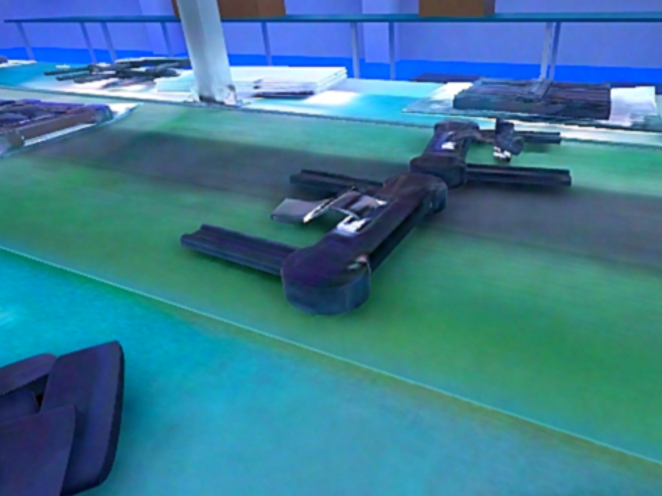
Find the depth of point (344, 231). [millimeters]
About 288 millimeters

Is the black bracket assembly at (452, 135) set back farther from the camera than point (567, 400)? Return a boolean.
True

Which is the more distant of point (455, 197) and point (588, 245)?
Point (455, 197)

